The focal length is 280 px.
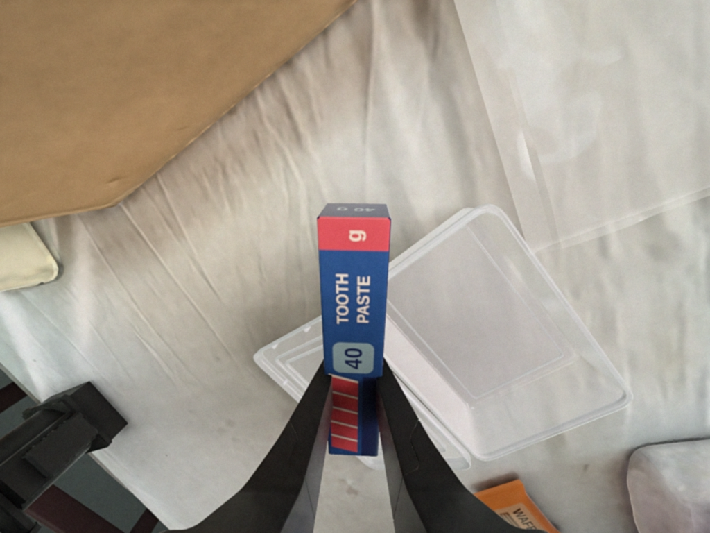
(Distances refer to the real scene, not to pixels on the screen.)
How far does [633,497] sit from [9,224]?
0.457 meters

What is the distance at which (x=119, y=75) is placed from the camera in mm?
102

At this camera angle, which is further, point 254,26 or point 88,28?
point 254,26

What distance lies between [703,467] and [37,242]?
517mm

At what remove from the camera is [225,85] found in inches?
5.73

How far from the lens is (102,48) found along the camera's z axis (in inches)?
3.44

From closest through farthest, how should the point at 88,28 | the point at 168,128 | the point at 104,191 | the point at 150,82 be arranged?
the point at 88,28
the point at 150,82
the point at 168,128
the point at 104,191

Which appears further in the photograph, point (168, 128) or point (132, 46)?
point (168, 128)

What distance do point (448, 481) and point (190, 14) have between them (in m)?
0.163

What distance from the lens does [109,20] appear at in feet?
0.262

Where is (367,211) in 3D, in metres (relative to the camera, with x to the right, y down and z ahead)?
(0.004, -0.019, 0.098)

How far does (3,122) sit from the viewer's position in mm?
92

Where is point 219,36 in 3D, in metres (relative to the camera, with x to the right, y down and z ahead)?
(-0.052, -0.089, 0.109)

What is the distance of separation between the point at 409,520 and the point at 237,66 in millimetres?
188

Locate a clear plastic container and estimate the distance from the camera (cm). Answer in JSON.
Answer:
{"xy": [469, 368], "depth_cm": 21.7}

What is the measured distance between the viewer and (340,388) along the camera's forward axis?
0.389ft

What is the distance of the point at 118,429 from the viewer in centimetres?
28.3

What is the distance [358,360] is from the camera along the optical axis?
0.368 ft
